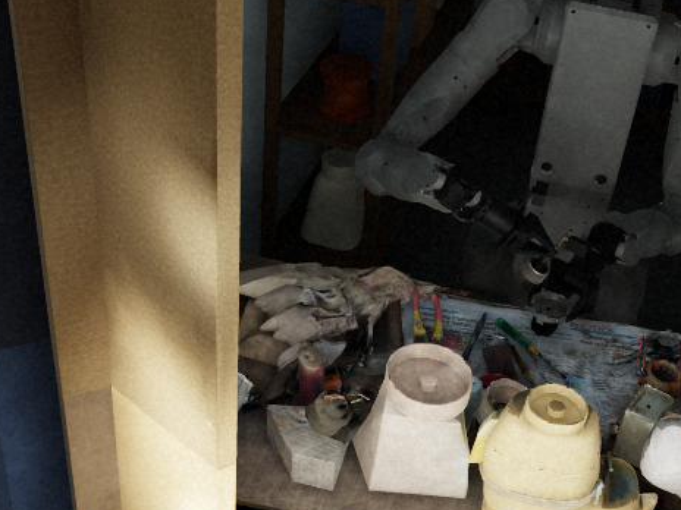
What depth would a depth sensor at the camera report for the beige rag cloth at (300,299)?
1. 1.94 m
2. 0.89 m
1. 1.94 m
Where along the depth axis is the newspaper wrapped block at (288,431), counting from the camera?
1. 2.76 m
2. 4.43 m
3. 1.72 m
4. 1.07 m
3. 1.72 m
At what distance from the camera does the yellow mixer grinder at (565,481) appear?
1. 0.74 m
2. 1.57 m
2. 1.57 m
the surface at (634,353) vs the surface at (678,116), which is further away
1. the surface at (634,353)
2. the surface at (678,116)
2. the surface at (678,116)
The surface at (627,440): less than 3 m from camera?
1. No
2. Yes
2. Yes
